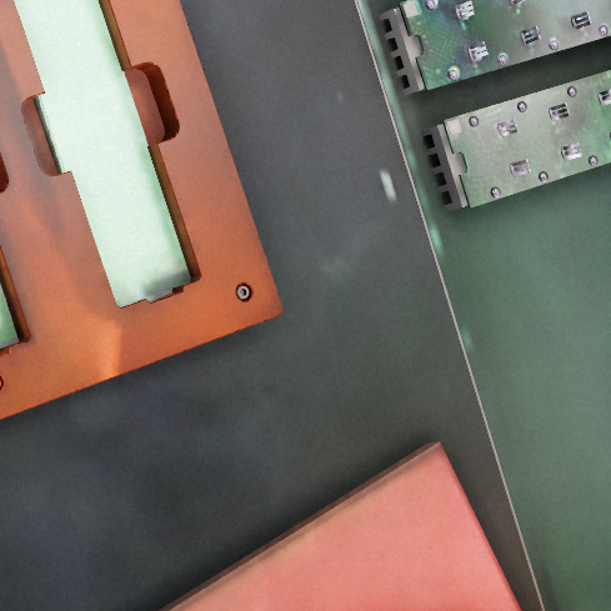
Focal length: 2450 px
The distance from the camera to the green circuit board @ (562, 128) comes out to 116 cm.
From the lens, the spot at pixel (581, 144) is about 117 cm away.
Along the camera's viewing axis, the spot at pixel (356, 374) is 112 cm out.
